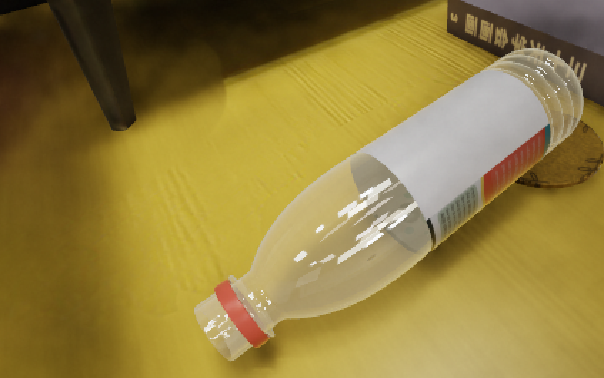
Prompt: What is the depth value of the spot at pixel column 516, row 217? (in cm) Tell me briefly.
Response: The camera is 19.4 cm from the spot at pixel column 516, row 217.

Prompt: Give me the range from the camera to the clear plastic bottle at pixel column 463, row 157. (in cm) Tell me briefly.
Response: 16.0 cm from the camera.

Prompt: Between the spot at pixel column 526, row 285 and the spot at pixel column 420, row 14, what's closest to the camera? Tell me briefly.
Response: The spot at pixel column 526, row 285, it seems.

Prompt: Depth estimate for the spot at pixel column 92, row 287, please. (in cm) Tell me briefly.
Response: Depth: 24.3 cm.

